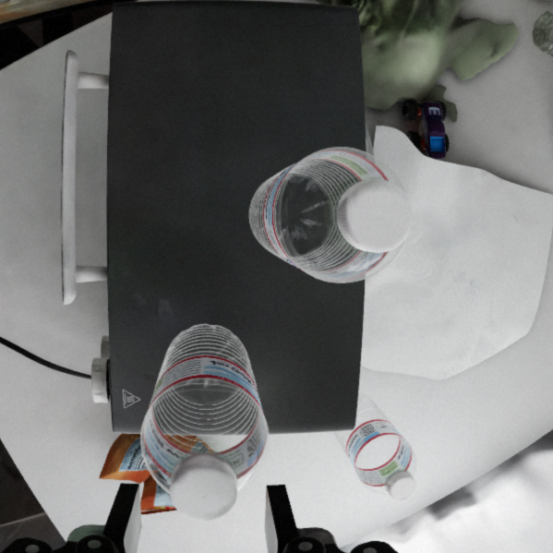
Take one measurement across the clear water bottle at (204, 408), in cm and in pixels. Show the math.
Actual size ≈ 5.4 cm
Edges: (148, 408), (262, 409)
Size in the image = √((262 - 148)² + (409 - 408)²) = 114 px
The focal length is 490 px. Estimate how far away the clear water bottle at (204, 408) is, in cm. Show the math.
Depth = focal length · actual size / size in the image = 490 · 5.4 / 114 = 23.2 cm
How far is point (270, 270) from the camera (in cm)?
36.4
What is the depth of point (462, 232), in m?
0.554
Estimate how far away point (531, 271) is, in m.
0.563
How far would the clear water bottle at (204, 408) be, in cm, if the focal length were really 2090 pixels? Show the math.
Depth = focal length · actual size / size in the image = 2090 · 5.4 / 114 = 99.0 cm
